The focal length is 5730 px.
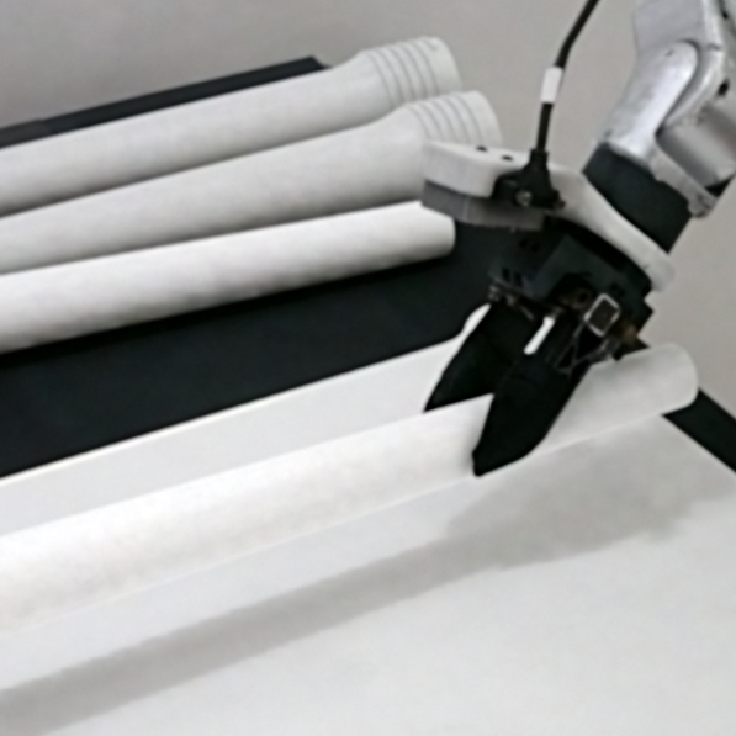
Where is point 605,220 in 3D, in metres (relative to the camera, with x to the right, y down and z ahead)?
(0.101, -0.063, 2.435)

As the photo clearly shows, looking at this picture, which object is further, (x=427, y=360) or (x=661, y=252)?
(x=427, y=360)

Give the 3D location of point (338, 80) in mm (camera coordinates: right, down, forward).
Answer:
(-15, -144, 2873)

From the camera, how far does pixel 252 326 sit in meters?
2.744

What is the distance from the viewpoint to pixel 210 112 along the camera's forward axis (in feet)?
9.362

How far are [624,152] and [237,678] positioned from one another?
28.2cm

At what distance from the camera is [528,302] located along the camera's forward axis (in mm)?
2473

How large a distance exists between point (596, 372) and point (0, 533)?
0.884ft

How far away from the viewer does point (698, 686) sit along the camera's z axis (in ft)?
7.801

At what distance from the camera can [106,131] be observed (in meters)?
2.842

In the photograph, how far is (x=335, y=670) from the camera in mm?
2396

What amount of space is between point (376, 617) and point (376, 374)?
212mm

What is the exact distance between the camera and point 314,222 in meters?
2.768

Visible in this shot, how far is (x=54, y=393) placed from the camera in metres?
2.691

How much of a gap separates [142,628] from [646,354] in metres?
0.255
